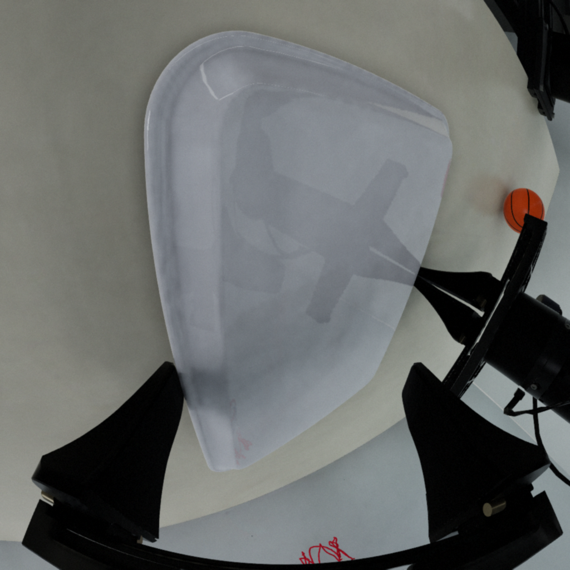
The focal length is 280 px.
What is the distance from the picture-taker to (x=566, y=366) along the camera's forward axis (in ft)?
0.322

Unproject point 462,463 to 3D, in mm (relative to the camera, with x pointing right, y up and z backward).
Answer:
(56, -56, -63)

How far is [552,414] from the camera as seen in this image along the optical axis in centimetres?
48.3

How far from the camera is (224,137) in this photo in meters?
0.061

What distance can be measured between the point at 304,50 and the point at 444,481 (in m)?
0.151

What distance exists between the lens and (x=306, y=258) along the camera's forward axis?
0.103 m

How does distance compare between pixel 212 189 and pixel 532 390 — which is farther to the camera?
pixel 532 390

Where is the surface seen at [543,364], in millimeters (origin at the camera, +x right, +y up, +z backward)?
(153, -47, -111)

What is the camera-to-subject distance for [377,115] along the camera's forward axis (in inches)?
3.49

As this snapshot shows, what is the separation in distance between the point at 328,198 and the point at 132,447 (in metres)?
0.106

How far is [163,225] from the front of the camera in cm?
7.1

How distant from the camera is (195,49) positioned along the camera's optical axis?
0.050 metres

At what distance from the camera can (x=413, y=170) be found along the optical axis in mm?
122

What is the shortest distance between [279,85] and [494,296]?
188 mm

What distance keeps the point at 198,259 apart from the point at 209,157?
3.0cm

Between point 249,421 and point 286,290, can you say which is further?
point 249,421

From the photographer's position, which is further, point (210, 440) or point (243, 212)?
point (210, 440)
